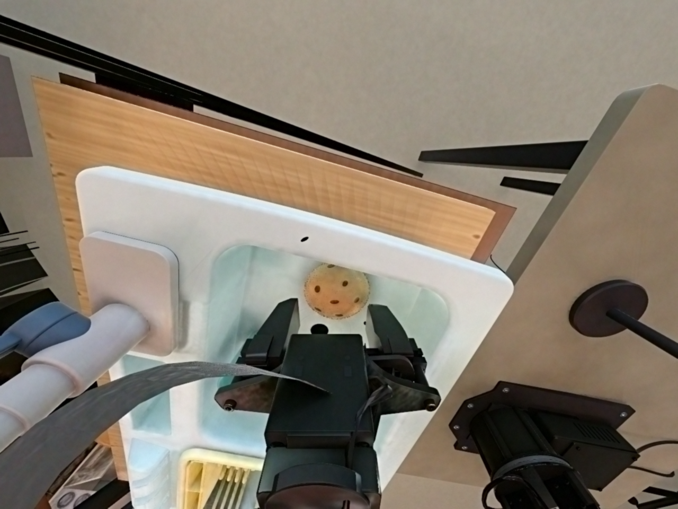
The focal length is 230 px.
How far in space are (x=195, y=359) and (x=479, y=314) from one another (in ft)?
0.666

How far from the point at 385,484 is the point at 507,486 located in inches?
6.60

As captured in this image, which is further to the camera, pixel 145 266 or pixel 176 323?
pixel 176 323

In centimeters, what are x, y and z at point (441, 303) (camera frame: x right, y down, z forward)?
(7.4, 3.5, 16.5)

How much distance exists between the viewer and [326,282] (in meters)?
0.175

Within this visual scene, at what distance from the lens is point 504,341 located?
290 mm

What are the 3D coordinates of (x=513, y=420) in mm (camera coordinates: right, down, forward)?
(238, 226, 313)

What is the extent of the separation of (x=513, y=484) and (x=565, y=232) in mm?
303

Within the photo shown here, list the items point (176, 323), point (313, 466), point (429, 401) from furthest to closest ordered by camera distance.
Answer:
point (176, 323), point (429, 401), point (313, 466)

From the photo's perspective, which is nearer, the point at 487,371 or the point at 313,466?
the point at 313,466

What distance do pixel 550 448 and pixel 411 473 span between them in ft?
0.778

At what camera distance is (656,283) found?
255mm

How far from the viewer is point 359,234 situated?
13.1 centimetres

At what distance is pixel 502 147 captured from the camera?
0.428 metres

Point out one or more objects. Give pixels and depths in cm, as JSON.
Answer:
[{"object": "yellow dish rack", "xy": [205, 465], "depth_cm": 21.3}, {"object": "faucet spout", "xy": [61, 356], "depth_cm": 10.9}, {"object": "brown spotted ball", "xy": [342, 296], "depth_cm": 17.5}]

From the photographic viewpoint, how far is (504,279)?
140mm

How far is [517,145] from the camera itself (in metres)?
0.393

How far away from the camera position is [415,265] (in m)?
0.137
